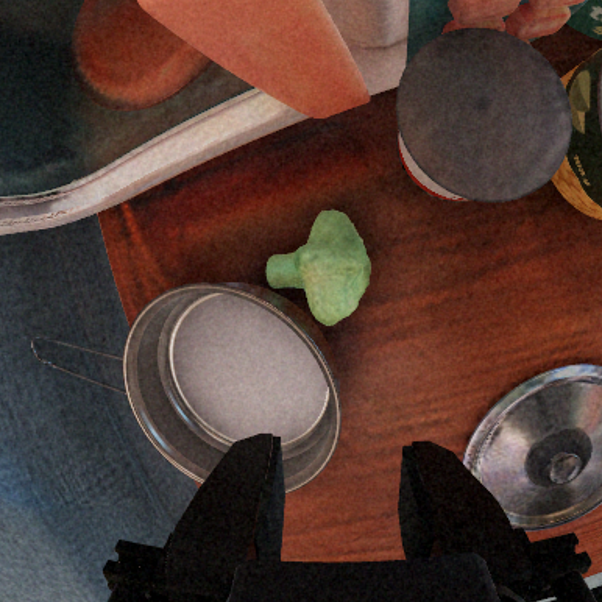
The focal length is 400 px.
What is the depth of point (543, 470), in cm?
16.2
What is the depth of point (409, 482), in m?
0.087
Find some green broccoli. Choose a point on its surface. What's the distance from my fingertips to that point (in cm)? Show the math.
Where the fingertips would meet: pixel (341, 474), depth ≈ 10.5 cm
Green broccoli: pixel (328, 258), depth ≈ 13.1 cm
Ahead = object depth - fingertip depth = 13.1 - 10.5 = 2.6 cm
Right of the fingertips ≈ -0.4 cm
Down from the fingertips ≈ -6.2 cm
Distance = sqrt(ahead^2 + right^2 + down^2) = sqrt(2.6^2 + (-0.4)^2 + (-6.2)^2) = 6.7 cm
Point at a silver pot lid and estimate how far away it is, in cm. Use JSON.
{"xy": [570, 434], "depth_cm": 15.6}
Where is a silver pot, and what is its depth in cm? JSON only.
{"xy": [211, 345], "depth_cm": 17.6}
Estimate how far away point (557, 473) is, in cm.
15.2
